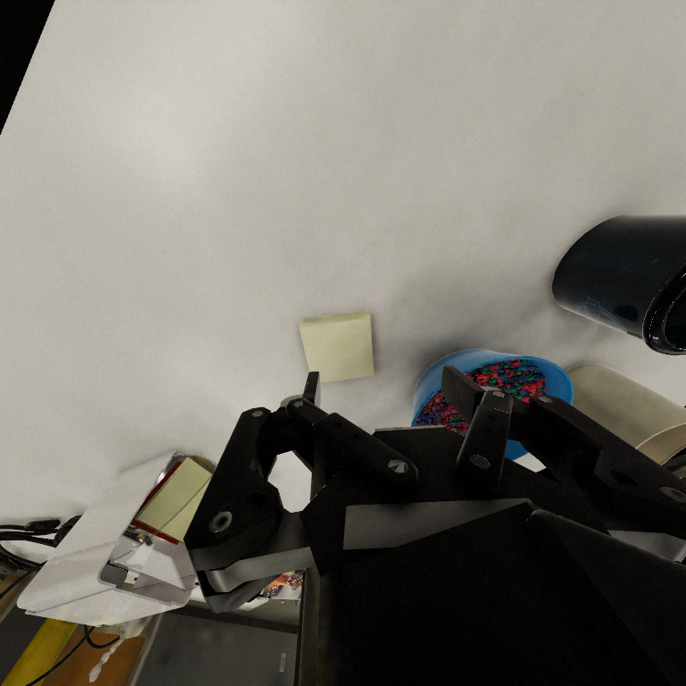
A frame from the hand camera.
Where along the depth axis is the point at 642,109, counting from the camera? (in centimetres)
18.0 centimetres
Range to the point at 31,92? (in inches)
6.1 inches
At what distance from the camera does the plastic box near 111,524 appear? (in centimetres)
26.1 centimetres
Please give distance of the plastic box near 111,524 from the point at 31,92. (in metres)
0.398 metres
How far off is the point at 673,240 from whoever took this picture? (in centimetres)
16.4 centimetres
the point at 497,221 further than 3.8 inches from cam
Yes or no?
yes
